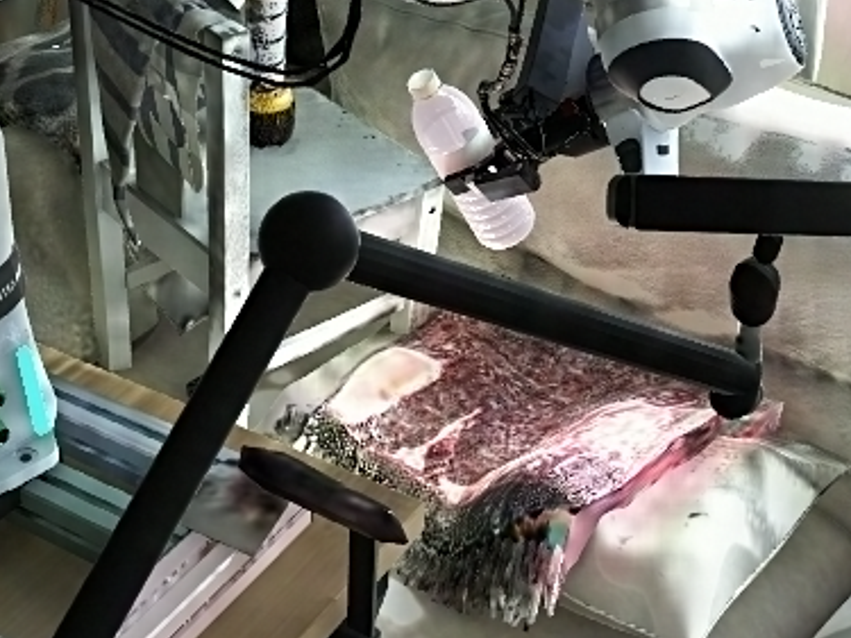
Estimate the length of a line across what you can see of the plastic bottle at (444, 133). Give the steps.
True span: about 6.1 cm
Endpoints: (422, 147), (478, 113)
Span in the image = sqrt((478 - 422)^2 + (147 - 113)^2) = 66 px
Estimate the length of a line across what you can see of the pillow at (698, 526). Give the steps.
True span: about 12.9 cm
Endpoints: (651, 486), (757, 576)
Span in the image = sqrt((757 - 651)^2 + (576 - 486)^2) = 139 px
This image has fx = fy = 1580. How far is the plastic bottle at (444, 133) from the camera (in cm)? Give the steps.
Depth = focal length * true span / span in the image = 1580 * 6.1 / 66 = 146.0 cm
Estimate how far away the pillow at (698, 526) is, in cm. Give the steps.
Depth = focal length * true span / span in the image = 1580 * 12.9 / 139 = 146.6 cm
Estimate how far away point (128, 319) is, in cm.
179.1
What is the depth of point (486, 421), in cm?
160.0
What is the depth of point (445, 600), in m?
1.479
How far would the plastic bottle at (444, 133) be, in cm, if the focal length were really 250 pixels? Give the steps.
Depth = focal length * true span / span in the image = 250 * 6.1 / 66 = 23.1 cm
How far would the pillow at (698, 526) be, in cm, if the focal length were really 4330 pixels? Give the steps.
Depth = focal length * true span / span in the image = 4330 * 12.9 / 139 = 401.8 cm
